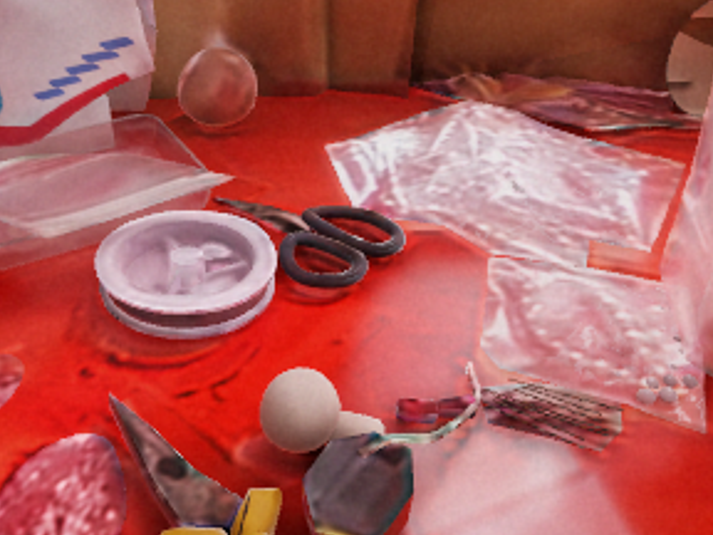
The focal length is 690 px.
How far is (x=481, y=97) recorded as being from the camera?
1.602 feet

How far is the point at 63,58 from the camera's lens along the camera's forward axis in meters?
0.320

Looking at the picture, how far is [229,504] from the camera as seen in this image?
20.3 centimetres

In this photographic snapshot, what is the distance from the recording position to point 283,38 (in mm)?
454

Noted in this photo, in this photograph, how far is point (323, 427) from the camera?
0.729ft

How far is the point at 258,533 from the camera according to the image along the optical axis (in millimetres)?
191

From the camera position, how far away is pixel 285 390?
22.2cm

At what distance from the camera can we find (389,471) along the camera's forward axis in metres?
0.213

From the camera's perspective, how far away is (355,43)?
471 mm
